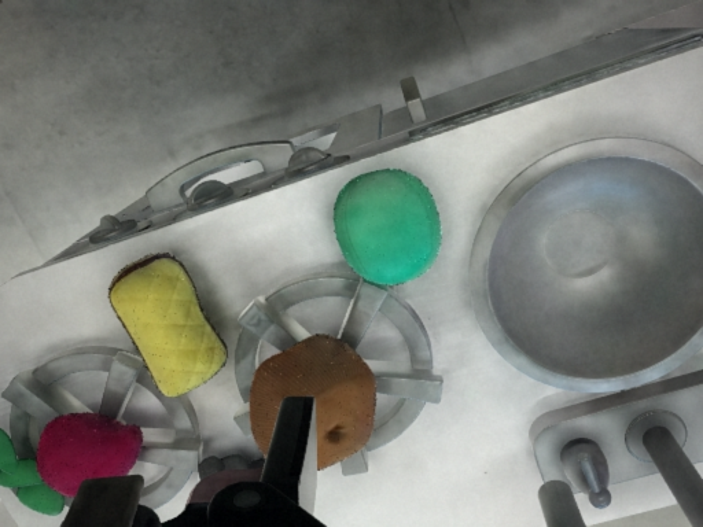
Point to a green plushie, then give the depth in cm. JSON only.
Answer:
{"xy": [400, 223], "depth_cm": 39.1}

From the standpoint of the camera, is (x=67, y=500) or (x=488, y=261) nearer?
(x=488, y=261)

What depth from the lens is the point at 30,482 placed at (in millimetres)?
475

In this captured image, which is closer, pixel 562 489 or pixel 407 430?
pixel 562 489

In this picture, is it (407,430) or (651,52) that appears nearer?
(651,52)

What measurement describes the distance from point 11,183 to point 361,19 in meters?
0.49

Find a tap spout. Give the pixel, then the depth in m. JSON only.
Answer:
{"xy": [683, 490], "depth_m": 0.404}

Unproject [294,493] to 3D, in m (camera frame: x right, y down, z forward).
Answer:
(-0.009, 0.038, 0.117)

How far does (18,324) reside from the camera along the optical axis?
48.0 cm

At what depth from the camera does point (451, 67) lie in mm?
846

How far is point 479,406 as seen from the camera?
48.3 centimetres

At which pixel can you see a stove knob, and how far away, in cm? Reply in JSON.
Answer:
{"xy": [107, 221], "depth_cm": 49.8}

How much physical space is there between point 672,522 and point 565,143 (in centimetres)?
82.5

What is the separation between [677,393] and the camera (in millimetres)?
456

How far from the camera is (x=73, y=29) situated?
2.786 ft

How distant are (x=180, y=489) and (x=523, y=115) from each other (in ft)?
1.13

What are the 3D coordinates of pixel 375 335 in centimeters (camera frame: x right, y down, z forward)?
(1.6, 4.8, 47.0)

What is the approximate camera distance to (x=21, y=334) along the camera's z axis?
482mm

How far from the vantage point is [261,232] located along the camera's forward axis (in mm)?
452

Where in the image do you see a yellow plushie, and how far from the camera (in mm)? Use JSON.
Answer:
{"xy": [169, 331], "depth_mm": 423}

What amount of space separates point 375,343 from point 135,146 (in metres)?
0.55

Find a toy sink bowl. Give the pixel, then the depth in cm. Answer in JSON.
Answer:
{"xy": [586, 221], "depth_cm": 48.6}

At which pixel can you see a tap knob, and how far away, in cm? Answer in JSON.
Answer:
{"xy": [582, 465], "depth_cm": 42.3}
